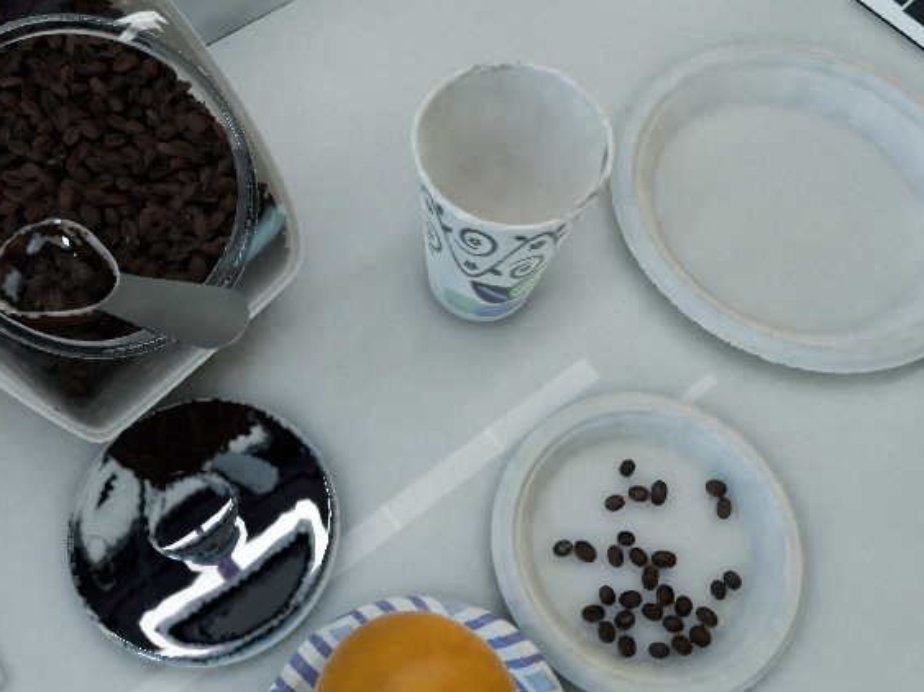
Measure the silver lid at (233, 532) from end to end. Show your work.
True span ≈ 12.9 cm
Endpoints: (67, 532), (339, 532)
Span in pixels = 339 - 67 = 272 px
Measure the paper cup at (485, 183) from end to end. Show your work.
True span ≈ 10.9 cm
Endpoints: (427, 265), (563, 74)
Span in pixels = √((563 - 427)² + (265 - 74)²) = 234 px
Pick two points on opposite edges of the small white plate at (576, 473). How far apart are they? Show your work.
True span ≈ 15.2 cm
Endpoints: (541, 424), (757, 680)
Span in pixels = √((757 - 541)² + (680 - 424)²) = 335 px
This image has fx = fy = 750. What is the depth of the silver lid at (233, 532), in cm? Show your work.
Depth = focal length × true span / span in pixels = 750 × 12.9 / 272 = 35.6 cm
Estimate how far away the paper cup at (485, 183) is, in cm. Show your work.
Depth = focal length × true span / span in pixels = 750 × 10.9 / 234 = 34.9 cm
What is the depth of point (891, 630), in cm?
36.5
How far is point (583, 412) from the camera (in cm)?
38.3
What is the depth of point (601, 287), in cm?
42.8
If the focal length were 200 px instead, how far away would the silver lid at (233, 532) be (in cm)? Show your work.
Depth = focal length × true span / span in pixels = 200 × 12.9 / 272 = 9.5 cm
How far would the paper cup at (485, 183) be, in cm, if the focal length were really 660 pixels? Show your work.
Depth = focal length × true span / span in pixels = 660 × 10.9 / 234 = 30.7 cm
